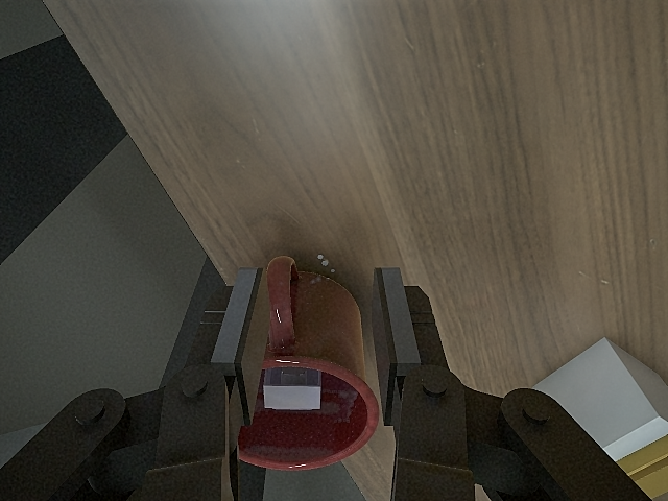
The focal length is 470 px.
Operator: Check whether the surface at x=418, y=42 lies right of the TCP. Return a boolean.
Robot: true
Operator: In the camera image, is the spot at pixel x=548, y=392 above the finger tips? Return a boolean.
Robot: False.
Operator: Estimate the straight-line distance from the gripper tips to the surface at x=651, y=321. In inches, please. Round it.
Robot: Roughly 12 inches.
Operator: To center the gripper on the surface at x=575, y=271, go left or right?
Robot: Right, no doubt.
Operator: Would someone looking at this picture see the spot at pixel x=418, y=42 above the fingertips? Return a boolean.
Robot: True.
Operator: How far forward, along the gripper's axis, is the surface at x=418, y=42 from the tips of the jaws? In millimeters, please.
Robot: 136 millimeters in the pointing direction.
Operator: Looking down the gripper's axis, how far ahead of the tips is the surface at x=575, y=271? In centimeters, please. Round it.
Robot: Still 14 centimeters.
